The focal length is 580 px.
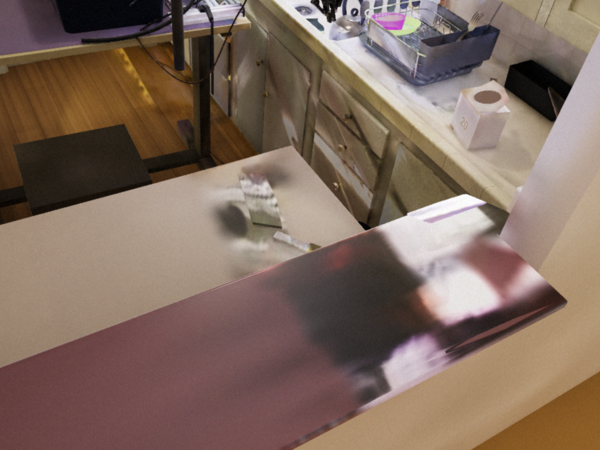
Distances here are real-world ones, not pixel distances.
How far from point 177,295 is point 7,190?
1.65 meters

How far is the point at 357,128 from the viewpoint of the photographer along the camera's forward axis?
204.1cm

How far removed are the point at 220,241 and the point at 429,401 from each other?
62.1cm

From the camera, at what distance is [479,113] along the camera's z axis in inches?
64.19

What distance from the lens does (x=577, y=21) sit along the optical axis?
4.839ft

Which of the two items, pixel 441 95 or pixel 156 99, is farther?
pixel 156 99

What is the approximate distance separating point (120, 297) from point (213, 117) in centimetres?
217.2

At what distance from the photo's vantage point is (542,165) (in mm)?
1072

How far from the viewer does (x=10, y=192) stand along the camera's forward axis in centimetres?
252.0

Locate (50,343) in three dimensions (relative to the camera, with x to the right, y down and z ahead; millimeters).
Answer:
(-492, 233, 1151)

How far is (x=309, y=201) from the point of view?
59.09 inches

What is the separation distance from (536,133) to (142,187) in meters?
1.20

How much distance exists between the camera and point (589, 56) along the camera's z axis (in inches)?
36.58

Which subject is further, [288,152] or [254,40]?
[254,40]

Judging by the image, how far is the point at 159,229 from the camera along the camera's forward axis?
138.9 cm

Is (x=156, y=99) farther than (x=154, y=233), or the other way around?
(x=156, y=99)

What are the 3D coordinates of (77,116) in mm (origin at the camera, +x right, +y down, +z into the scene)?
(-1212, -592, 3178)
